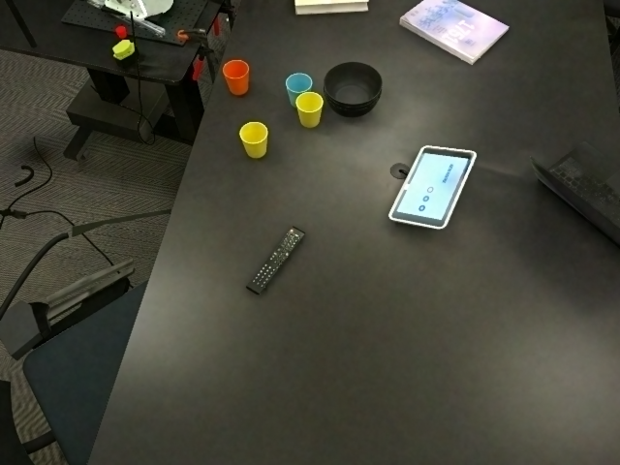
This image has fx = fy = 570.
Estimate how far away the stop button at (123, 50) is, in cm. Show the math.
Actual size ≈ 8.3 cm
Edge pixels: (122, 39), (125, 67)
Apparent size = sqrt((125 - 122)^2 + (67 - 39)^2) = 28 px
Distance from the camera = focal length * actual size / apparent size = 570 * 8.3 / 28 = 169.0 cm
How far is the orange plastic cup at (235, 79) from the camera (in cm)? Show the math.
Actual size ≈ 10.2 cm
Edge pixels: (235, 60), (235, 94)
Apparent size = 94 - 60 = 34 px
Distance from the camera = focal length * actual size / apparent size = 570 * 10.2 / 34 = 171.0 cm
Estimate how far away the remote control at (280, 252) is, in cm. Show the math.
Actual size ≈ 21.0 cm
Edge pixels: (251, 291), (299, 228)
Apparent size = sqrt((299 - 251)^2 + (291 - 228)^2) = 79 px
Distance from the camera = focal length * actual size / apparent size = 570 * 21.0 / 79 = 151.5 cm
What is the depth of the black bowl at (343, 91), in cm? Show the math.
Actual size ≈ 17.3 cm
Edge pixels: (323, 84), (382, 84)
Apparent size = 382 - 323 = 59 px
Distance from the camera = focal length * actual size / apparent size = 570 * 17.3 / 59 = 167.1 cm
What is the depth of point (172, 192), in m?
2.45
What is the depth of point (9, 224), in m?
2.38
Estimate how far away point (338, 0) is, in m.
1.90
